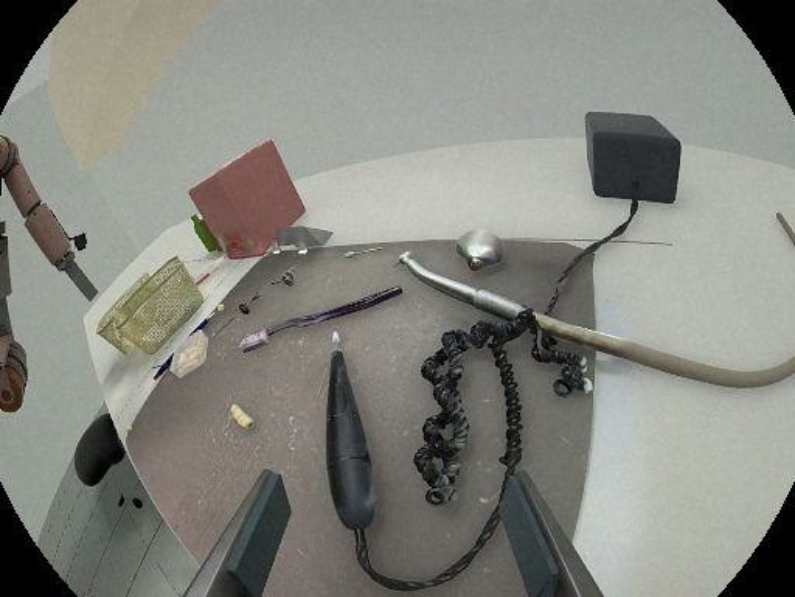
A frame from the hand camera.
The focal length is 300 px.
- distance from fingertips to the silver rotary handpiece at x=466, y=296: 187 millimeters.
- gripper advance needed to reach the black rotary handpiece at x=345, y=415: 96 millimeters.
- the black coiled cord at x=573, y=373 height off gripper centerline, wrist view: 9 millimeters up.
- the black rotary handpiece at x=345, y=415 left-right relation to gripper: Left.
- the black coiled cord at x=573, y=373 lateral offset from the gripper axis: 114 millimeters to the right.
- the purple toothbrush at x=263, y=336 L/R of the fingertips: Left.
